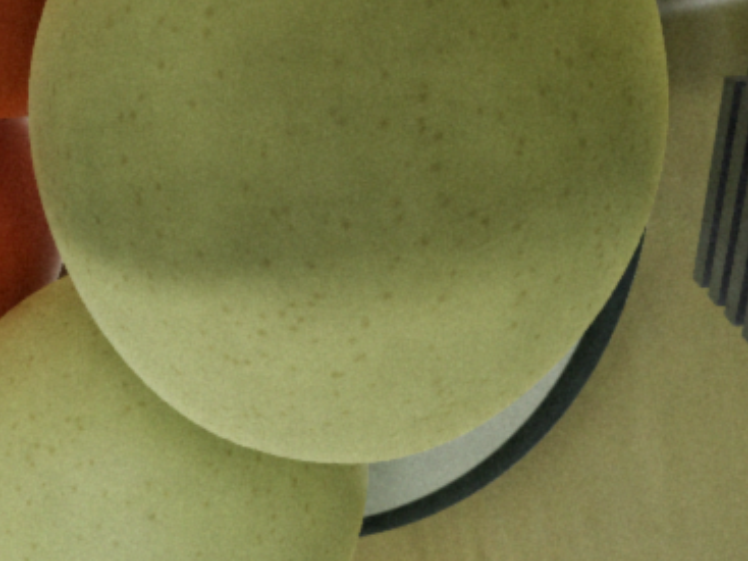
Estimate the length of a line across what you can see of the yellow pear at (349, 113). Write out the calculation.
Real span ≈ 6.4 cm
Edges: (29, 113), (668, 113)
Span in the image = 668 - 29 = 639 px
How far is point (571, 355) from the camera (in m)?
0.14
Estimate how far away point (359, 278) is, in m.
0.08
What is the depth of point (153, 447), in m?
0.12
